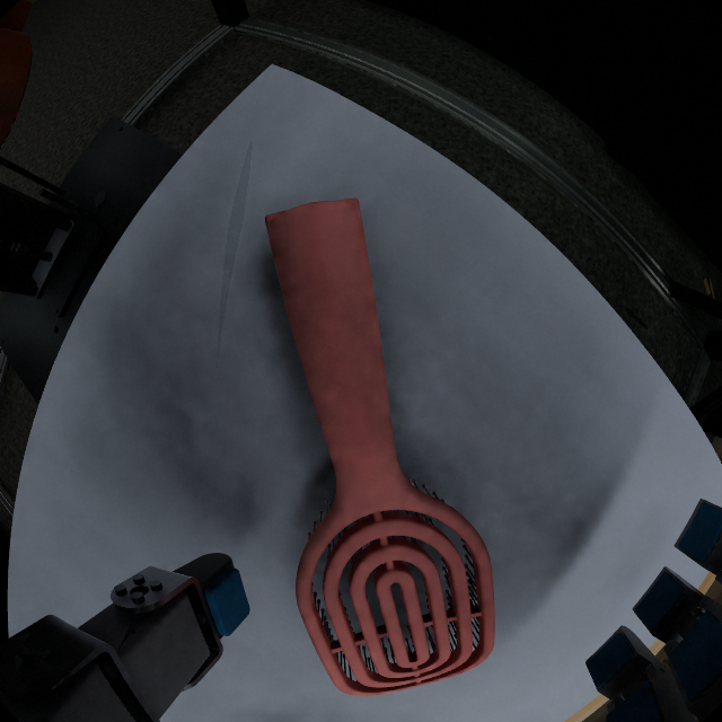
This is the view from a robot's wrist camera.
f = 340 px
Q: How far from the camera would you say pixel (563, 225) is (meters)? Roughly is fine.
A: 0.82 m.
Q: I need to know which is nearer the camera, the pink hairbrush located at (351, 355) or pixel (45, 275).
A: The pink hairbrush located at (351, 355).
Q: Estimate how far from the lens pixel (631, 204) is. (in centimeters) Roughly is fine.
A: 82 cm.
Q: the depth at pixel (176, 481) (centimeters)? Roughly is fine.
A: 14 cm.
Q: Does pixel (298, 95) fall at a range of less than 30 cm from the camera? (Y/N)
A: Y.
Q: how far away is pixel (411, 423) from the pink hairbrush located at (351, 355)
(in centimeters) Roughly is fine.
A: 5 cm.
